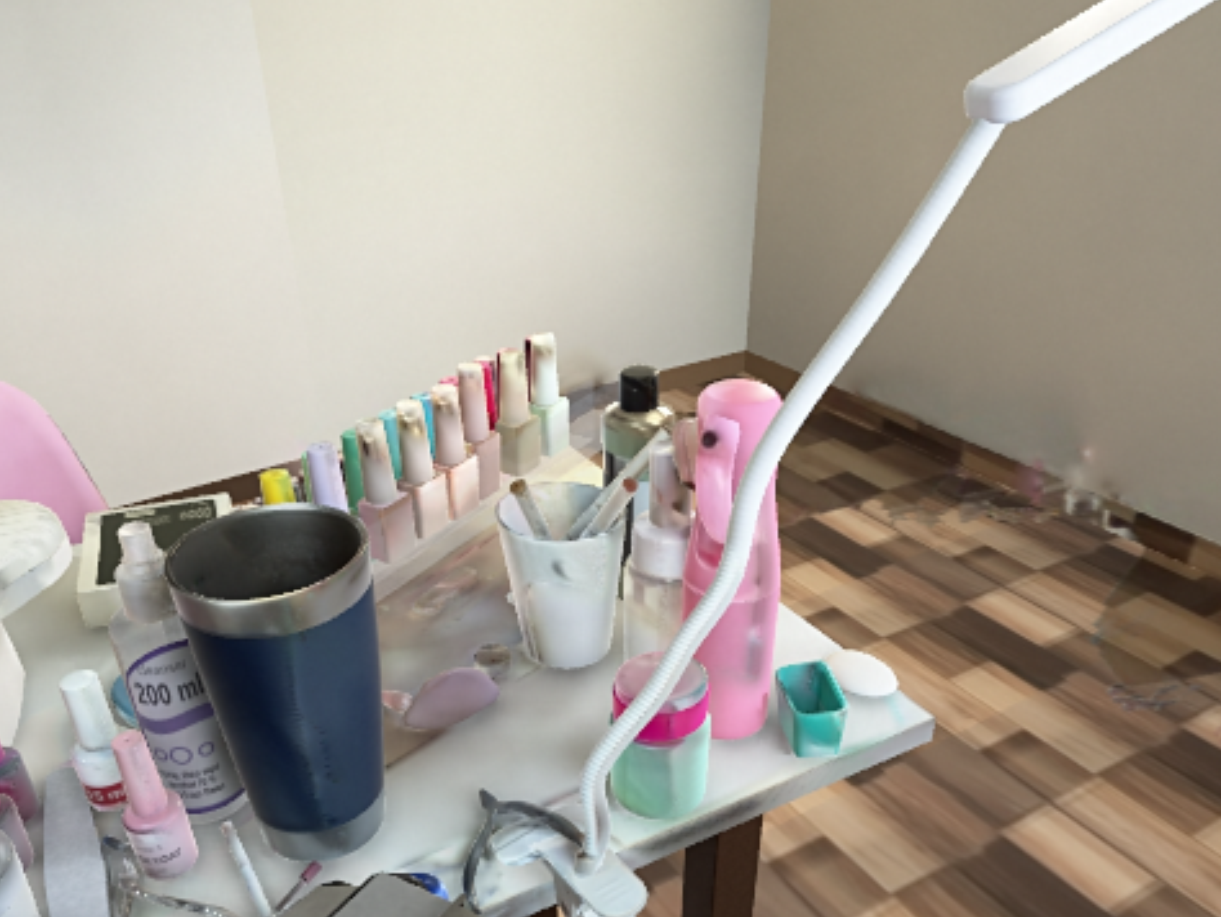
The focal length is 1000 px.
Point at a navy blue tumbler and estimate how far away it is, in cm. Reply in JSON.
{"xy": [307, 598], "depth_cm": 42.5}
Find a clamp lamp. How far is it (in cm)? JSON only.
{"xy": [1139, 19], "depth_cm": 39.2}
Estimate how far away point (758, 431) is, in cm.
49.2
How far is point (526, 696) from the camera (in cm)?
63.1
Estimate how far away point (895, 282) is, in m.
0.42
